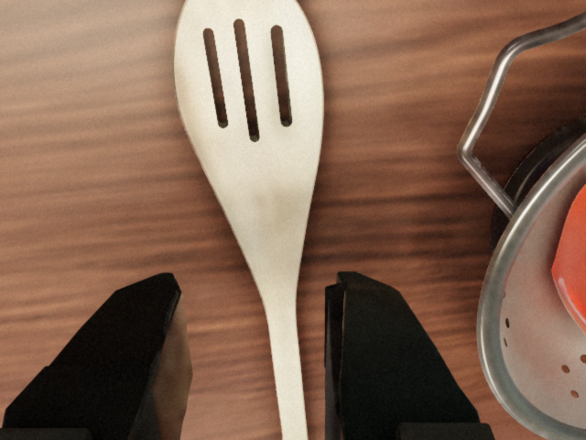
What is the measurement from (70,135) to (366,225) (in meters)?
0.075

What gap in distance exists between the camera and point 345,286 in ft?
0.294

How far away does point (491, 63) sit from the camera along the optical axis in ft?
0.422

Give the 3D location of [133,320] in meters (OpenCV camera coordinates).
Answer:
(-0.024, 0.015, 0.084)

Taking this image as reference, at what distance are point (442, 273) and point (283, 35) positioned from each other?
0.260 ft

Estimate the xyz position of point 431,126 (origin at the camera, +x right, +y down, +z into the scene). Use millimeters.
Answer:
(34, -23, 133)

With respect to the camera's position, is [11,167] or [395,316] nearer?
[395,316]

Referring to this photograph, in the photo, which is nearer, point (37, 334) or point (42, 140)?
point (42, 140)

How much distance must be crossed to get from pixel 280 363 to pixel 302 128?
0.219ft

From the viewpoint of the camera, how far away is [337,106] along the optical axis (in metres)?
0.128

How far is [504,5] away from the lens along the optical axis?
123mm

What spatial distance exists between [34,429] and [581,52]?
13.6 cm

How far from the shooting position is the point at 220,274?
143 millimetres

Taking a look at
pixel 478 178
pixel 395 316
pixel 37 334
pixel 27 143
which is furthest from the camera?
pixel 37 334

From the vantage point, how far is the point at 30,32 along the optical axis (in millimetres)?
112

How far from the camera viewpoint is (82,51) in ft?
0.378

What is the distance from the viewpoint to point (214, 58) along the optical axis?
119mm
